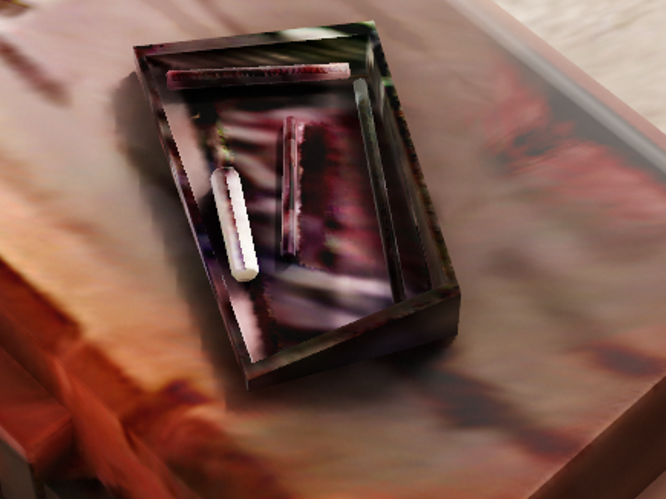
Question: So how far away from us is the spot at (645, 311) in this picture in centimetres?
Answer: About 74.3 centimetres.

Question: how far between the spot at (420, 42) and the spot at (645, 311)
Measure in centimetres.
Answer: About 13.0 centimetres.

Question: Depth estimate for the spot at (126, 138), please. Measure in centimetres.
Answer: About 78.1 centimetres.

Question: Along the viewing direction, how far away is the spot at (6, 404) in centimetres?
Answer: About 75.3 centimetres.

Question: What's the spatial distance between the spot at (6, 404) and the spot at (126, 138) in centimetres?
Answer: About 9.8 centimetres.

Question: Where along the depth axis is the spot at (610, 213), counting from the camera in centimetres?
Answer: About 76.4 centimetres.

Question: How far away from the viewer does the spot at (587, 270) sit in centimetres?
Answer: About 75.2 centimetres.

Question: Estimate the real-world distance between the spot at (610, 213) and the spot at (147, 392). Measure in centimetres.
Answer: About 16.3 centimetres.

